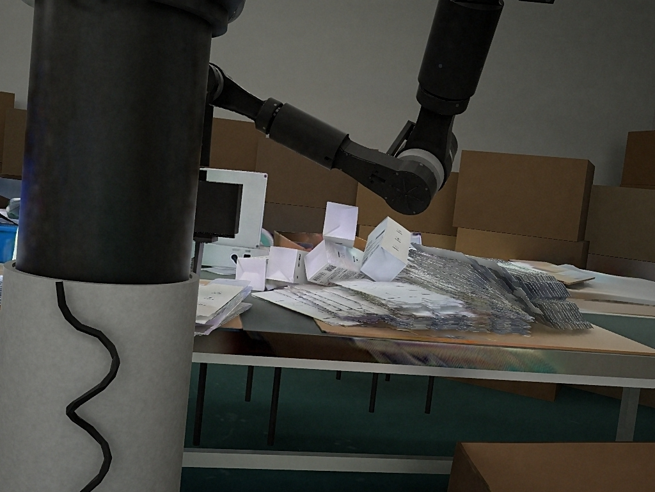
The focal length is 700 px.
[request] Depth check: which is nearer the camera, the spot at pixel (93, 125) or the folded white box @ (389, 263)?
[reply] the spot at pixel (93, 125)
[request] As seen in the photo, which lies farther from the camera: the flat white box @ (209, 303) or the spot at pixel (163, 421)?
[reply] the flat white box @ (209, 303)
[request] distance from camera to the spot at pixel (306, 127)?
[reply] 100.1cm
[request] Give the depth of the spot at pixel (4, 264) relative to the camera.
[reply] 63.5cm
